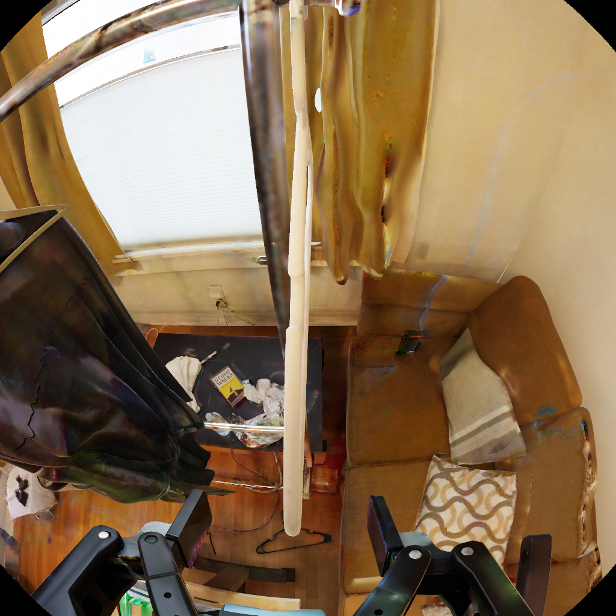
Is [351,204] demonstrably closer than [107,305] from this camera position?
No

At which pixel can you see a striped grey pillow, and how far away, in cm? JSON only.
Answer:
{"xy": [498, 433], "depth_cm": 77.3}

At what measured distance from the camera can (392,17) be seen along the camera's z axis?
462 millimetres

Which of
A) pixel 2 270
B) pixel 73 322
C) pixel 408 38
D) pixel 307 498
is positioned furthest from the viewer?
pixel 307 498

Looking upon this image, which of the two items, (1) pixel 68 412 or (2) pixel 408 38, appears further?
(2) pixel 408 38

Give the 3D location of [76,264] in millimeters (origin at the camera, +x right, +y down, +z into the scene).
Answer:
(-419, -79, 373)

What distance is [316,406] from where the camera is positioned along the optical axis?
3.687ft

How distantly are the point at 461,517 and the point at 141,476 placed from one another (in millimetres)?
945

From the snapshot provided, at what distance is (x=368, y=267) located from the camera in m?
1.231

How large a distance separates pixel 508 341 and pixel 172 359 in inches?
62.56

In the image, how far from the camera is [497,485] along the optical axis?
0.651 meters

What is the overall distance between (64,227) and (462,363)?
4.620 ft

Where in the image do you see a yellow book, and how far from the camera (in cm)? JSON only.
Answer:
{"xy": [236, 391], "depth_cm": 114.4}

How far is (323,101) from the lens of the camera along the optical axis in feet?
2.071

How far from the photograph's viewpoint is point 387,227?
966 millimetres

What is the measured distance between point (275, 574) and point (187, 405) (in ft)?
3.483

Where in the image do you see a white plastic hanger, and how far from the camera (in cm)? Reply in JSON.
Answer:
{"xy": [299, 290], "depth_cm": 12.7}

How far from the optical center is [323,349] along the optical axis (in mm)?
1367

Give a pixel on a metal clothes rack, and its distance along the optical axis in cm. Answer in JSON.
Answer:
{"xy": [257, 69], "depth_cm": 11.2}

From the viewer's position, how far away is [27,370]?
258 millimetres

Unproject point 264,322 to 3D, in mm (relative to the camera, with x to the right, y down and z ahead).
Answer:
(-307, 99, 1924)
